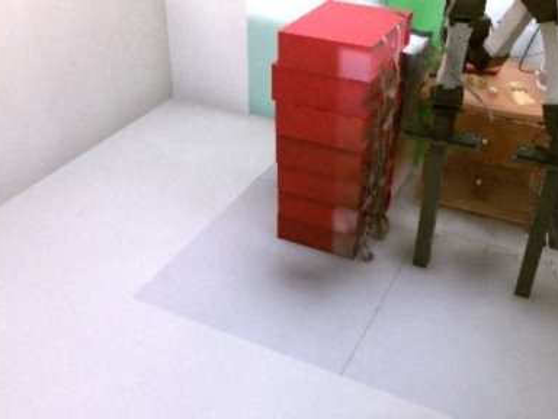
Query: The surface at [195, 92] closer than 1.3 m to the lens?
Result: No
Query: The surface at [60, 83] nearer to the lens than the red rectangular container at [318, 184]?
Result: No
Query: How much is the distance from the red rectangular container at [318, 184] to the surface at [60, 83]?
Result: 1.09 m
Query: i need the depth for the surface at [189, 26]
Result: 2.81 m
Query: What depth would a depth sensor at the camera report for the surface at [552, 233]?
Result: 2.04 m
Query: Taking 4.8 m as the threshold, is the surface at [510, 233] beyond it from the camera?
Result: No
